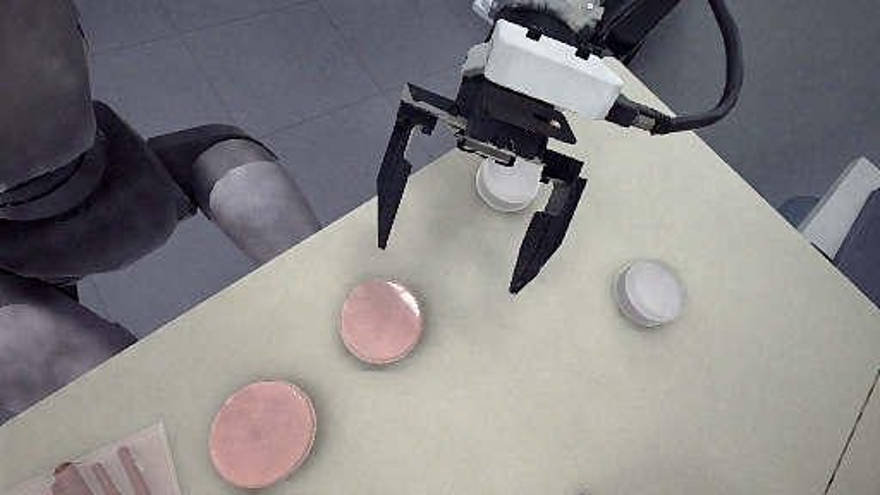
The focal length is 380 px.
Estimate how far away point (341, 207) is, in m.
1.14
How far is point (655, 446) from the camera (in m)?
0.27
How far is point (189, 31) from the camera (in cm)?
126.9
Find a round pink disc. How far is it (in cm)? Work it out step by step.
Position in the image: (253, 447)
Edge pixels: (227, 398), (296, 467)
Size in pixels = sqrt((296 - 227)**2 + (467 - 398)**2) = 98 px
Real size ~ 5.4 cm
Distance = focal length * real size / size in pixels = 380 * 5.4 / 98 = 20.9 cm
